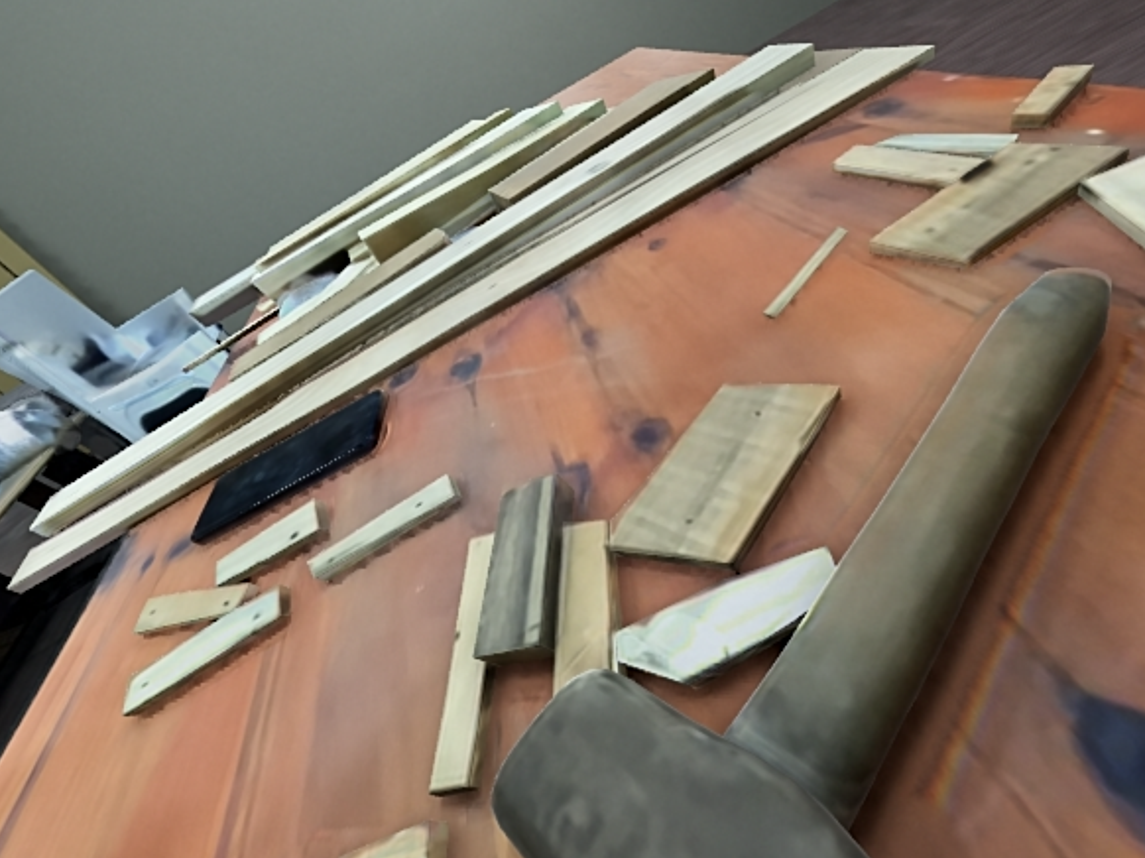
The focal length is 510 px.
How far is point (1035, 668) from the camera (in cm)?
14.1
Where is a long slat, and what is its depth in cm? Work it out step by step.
Position in the image: (120, 514)
Endpoints: (8, 586), (906, 47)
Apparent size = sqrt((906 - 8)^2 + (586 - 47)^2) = 1047 px
True size: about 88.6 cm
Distance = focal length * true size / apparent size = 510 * 88.6 / 1047 = 43.2 cm
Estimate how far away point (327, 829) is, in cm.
19.0
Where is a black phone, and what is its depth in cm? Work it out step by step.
Position in the image: (329, 443)
Endpoints: (198, 518), (385, 414)
Apparent size = sqrt((385 - 198)^2 + (518 - 414)^2) = 214 px
True size: about 15.7 cm
Distance = focal length * true size / apparent size = 510 * 15.7 / 214 = 37.4 cm
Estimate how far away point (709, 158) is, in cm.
43.7
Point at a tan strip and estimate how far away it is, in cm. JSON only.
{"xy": [599, 603], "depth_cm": 19.7}
